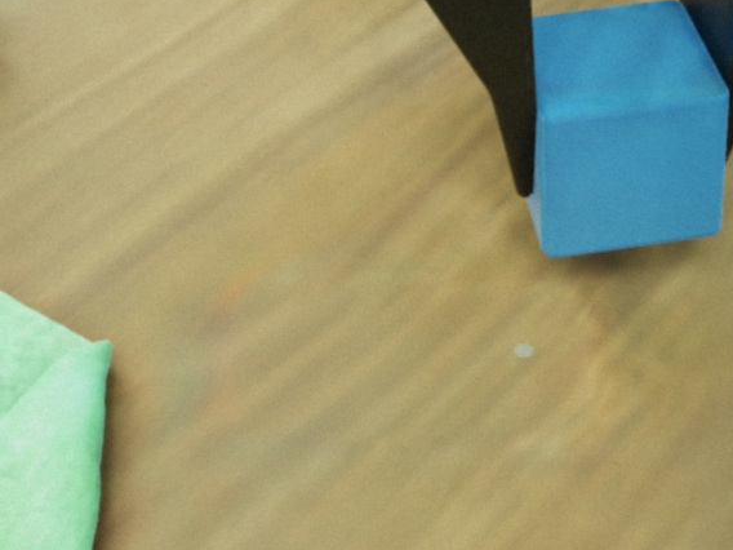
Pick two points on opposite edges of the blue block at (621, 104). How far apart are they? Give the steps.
Real size ≈ 4.0 cm
Edge pixels: (609, 6), (640, 246)
Size in the image = √((640 − 609)² + (246 − 6)²) = 242 px
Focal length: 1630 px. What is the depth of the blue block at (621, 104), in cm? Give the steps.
Depth = focal length × real size ÷ size in the image = 1630 × 4.0 ÷ 242 = 26.9 cm
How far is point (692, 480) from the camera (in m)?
0.251
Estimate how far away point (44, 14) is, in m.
0.352
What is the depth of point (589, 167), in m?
0.260
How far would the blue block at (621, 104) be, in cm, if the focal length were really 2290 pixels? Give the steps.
Depth = focal length × real size ÷ size in the image = 2290 × 4.0 ÷ 242 = 37.9 cm
